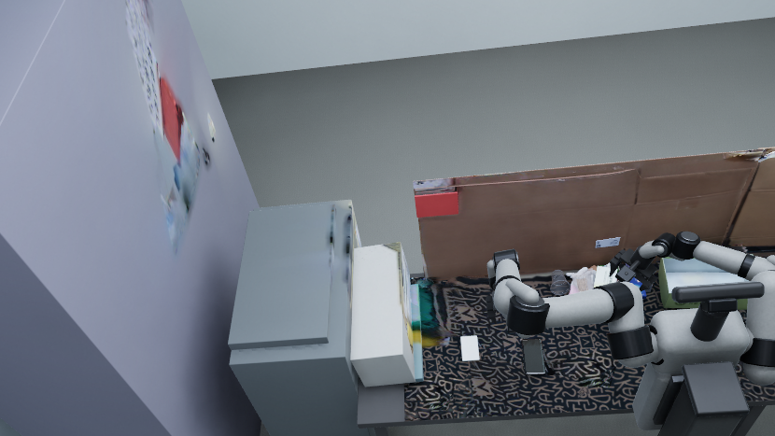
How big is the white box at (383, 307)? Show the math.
Physical size ≈ 47.8 cm
Endpoints: (381, 244), (387, 384)
Size in pixels = √((387 − 381)² + (384 − 244)²) = 140 px
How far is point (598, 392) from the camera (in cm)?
205.6
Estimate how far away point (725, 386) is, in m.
1.480
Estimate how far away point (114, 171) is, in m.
1.806
